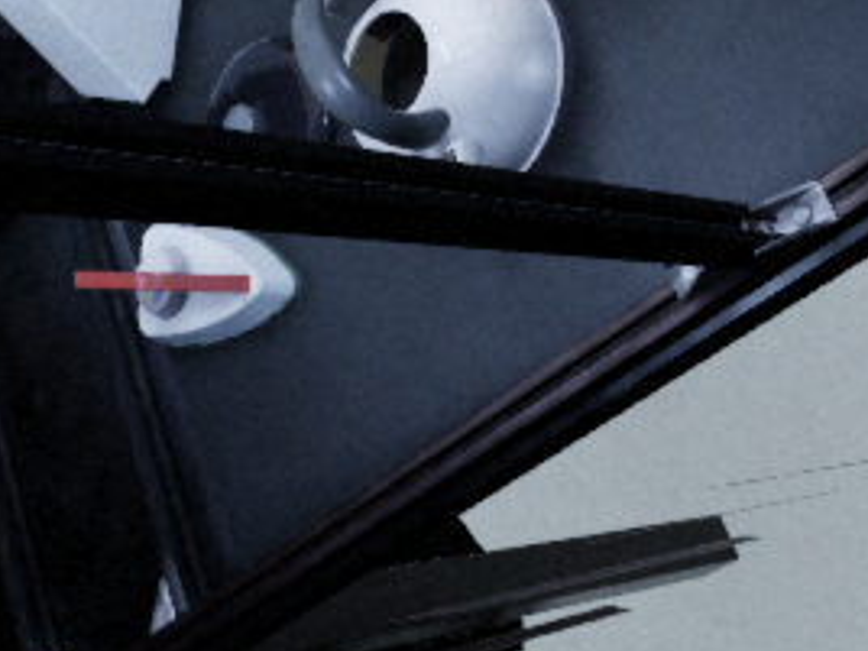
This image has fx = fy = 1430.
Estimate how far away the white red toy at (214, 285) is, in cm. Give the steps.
Physical size ≈ 13.4 cm
Edges: (75, 285), (301, 285)
Size in the image = 301 − 75 = 226 px
Depth = focal length × physical size ÷ size in the image = 1430 × 13.4 ÷ 226 = 84.8 cm
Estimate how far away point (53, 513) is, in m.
0.966
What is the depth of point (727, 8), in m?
0.639
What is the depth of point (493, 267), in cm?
72.0
